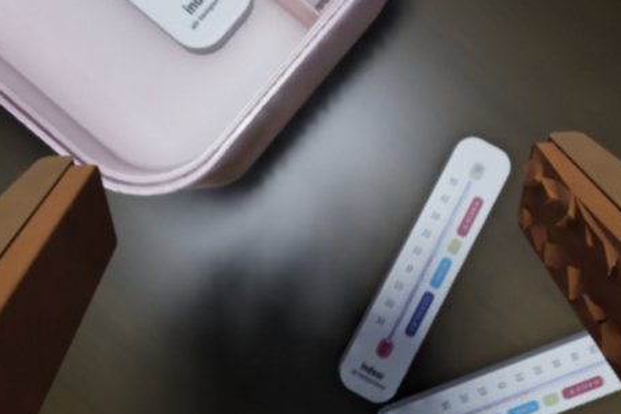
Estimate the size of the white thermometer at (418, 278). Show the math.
True size ≈ 14.4 cm
Edges: (358, 394), (490, 143)
Size in the image = √((490 - 358)² + (394 - 143)²) = 284 px
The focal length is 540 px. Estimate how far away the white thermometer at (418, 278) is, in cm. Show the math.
Distance from the camera = focal length · true size / size in the image = 540 · 14.4 / 284 = 27.4 cm
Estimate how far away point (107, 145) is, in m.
0.17
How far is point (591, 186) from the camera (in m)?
0.06
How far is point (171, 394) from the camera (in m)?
0.28
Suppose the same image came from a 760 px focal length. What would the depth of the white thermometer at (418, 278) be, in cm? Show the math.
Distance from the camera = focal length · true size / size in the image = 760 · 14.4 / 284 = 38.5 cm
